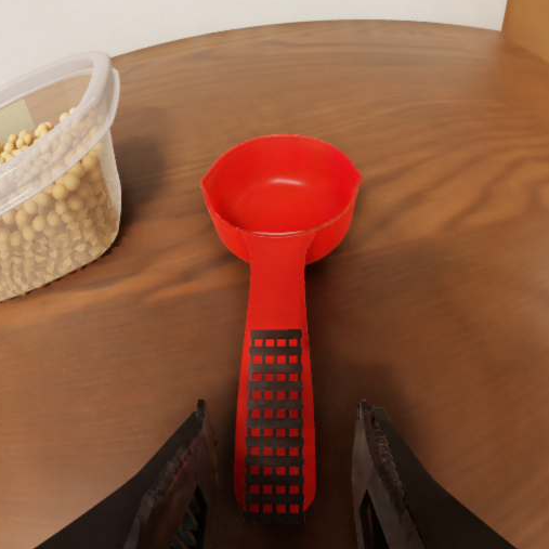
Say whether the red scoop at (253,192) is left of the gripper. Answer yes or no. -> Yes
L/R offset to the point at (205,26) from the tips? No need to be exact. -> Left: 10 centimetres
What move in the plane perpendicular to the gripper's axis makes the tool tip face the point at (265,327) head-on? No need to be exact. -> Left: 1 centimetre, then up: 2 centimetres
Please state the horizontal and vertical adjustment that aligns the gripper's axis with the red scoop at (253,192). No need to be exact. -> Left: 2 centimetres, up: 4 centimetres
